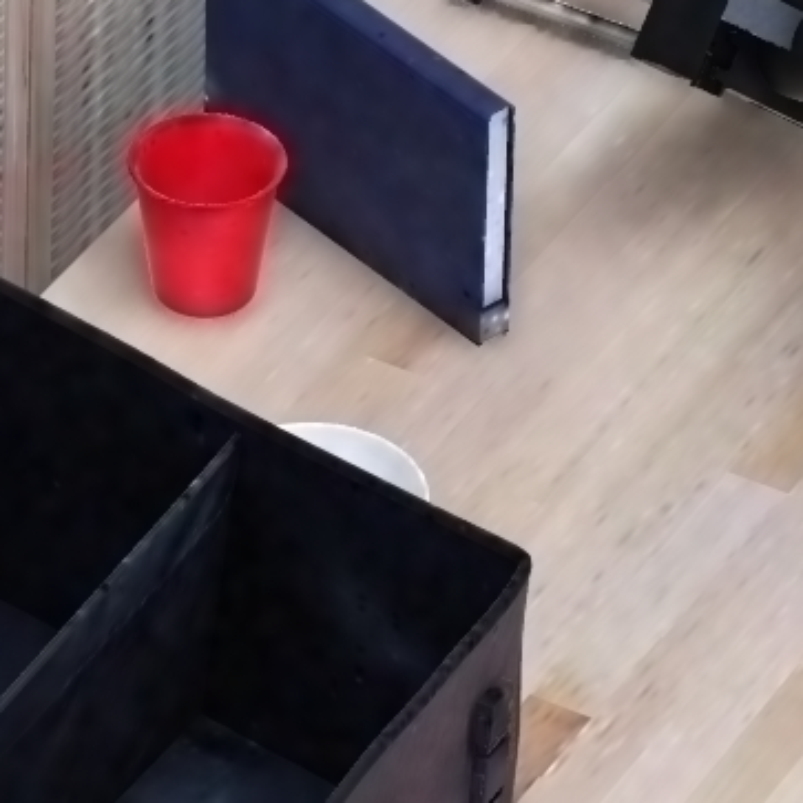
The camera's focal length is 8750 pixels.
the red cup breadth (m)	0.07
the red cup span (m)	0.10
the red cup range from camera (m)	4.39
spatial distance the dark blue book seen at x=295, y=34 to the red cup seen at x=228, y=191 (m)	0.09
